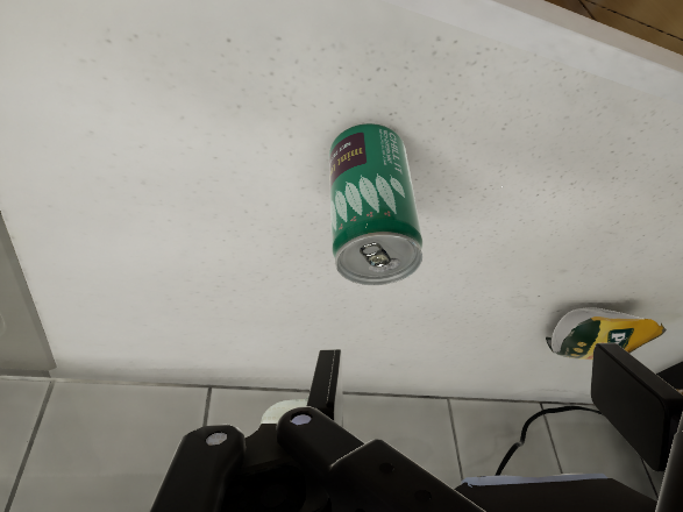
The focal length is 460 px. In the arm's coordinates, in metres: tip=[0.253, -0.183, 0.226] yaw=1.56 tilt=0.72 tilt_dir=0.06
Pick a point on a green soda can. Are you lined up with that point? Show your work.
Green soda can: pixel (358, 224)
Where the gripper would land if lowered straight down: (397, 60)
Offset right in the image: about -0.032 m
Offset up in the image: about -0.046 m
Image right, in the arm's axes = (cos(yaw), sin(yaw)) = (cos(1.56), sin(1.56)) = (0.011, 1.000)
Image up, in the arm's axes = (-sin(yaw), cos(yaw)) = (-1.000, 0.011)
Move = offset right * image right + offset up * image up = -0.032 * (0.011, 1.000) + (-0.046) * (-1.000, 0.011) = (0.046, -0.033) m
Target = tip + move = (0.253, -0.183) + (0.046, -0.033) = (0.299, -0.216) m
Distance to move = sqrt(0.046^2 + (-0.033)^2) = 0.057 m
Lined up (within 0.02 m)? 0.057 >= 0.02, so no
